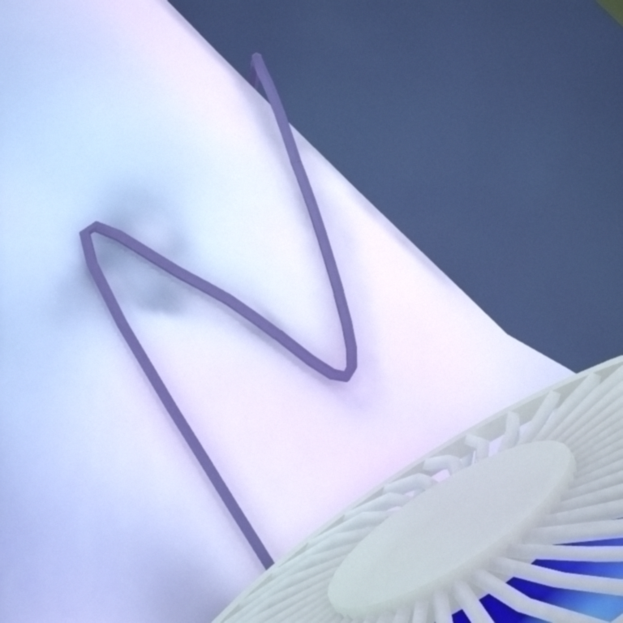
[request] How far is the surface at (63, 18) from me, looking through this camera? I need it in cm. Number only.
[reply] 59
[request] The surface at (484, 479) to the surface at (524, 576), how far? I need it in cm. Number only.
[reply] 5
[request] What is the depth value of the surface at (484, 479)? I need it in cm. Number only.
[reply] 45
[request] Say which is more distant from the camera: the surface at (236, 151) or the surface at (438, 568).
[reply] surface at (236, 151)
